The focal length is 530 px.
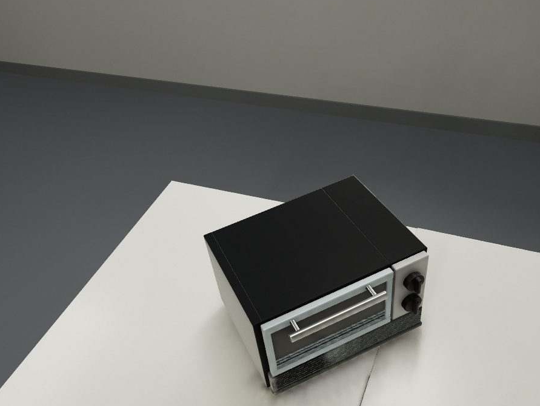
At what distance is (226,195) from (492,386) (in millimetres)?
691

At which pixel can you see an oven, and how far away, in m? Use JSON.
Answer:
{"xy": [342, 276], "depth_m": 0.785}

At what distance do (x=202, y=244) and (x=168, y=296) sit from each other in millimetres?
150

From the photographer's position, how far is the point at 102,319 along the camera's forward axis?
3.331 ft

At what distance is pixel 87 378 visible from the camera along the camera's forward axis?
92.0cm

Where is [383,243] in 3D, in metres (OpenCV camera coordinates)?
(0.175, 0.064, 0.825)

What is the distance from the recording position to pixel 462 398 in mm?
822

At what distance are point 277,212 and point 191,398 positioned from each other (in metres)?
0.34

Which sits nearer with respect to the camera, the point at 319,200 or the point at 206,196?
the point at 319,200

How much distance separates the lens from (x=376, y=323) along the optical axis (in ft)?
2.79

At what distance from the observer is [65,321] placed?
102.1 centimetres

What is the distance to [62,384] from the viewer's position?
91.5 centimetres

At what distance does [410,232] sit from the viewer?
32.93 inches

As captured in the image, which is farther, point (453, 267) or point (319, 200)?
point (453, 267)

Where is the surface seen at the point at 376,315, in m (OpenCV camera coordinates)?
(0.168, 0.178, 0.837)

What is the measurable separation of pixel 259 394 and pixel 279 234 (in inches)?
10.49

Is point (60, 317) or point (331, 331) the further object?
point (60, 317)

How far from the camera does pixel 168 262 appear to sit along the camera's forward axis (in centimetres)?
111.1
